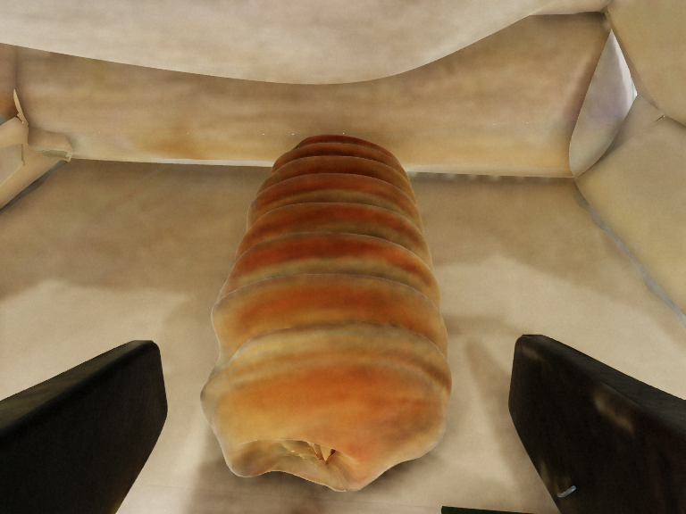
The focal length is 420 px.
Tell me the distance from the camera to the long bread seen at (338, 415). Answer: 8.3 cm.
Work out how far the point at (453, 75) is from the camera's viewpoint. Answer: 20.2 cm.
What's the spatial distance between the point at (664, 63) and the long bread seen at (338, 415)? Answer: 18.2 cm.
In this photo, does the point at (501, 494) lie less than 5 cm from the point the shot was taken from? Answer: No.
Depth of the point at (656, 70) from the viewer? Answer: 16.8 cm.
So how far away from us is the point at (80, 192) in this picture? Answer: 22.9 cm.
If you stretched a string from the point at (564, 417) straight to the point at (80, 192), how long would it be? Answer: 24.7 cm.
